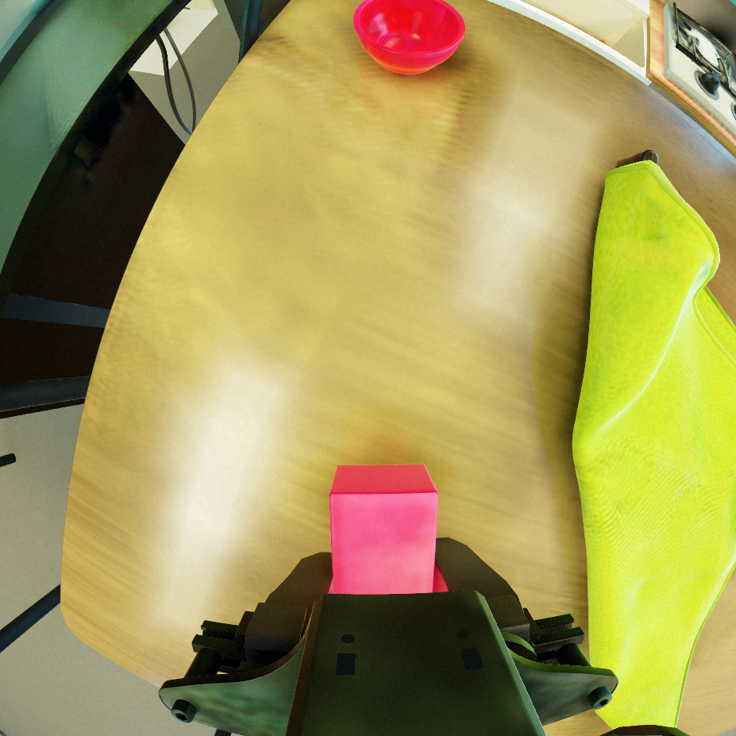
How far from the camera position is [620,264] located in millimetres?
113

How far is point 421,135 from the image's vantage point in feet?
0.483

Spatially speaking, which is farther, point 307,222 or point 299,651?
point 307,222

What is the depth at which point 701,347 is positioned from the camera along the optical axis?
13.9cm

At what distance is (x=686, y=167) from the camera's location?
5.81 inches

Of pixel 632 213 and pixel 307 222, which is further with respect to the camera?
pixel 307 222

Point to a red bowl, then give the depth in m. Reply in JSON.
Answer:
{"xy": [433, 25], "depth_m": 0.133}

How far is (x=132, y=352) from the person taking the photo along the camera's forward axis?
0.149 meters

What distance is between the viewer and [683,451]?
146 mm

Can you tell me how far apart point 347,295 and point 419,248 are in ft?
0.111

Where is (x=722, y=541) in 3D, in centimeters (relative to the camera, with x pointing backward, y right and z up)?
(-14.2, 19.9, -9.6)

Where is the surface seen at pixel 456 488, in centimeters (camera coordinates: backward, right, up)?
(-15.1, 3.6, -4.9)

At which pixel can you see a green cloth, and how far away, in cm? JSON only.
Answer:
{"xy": [663, 567], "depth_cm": 13.8}

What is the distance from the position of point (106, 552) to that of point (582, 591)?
23.7cm

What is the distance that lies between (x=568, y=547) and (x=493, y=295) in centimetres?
11.9

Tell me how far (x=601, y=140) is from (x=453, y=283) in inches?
4.44

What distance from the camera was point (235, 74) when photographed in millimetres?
146

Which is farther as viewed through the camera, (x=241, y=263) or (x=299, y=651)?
(x=241, y=263)

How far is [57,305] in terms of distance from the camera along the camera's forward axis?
382 mm
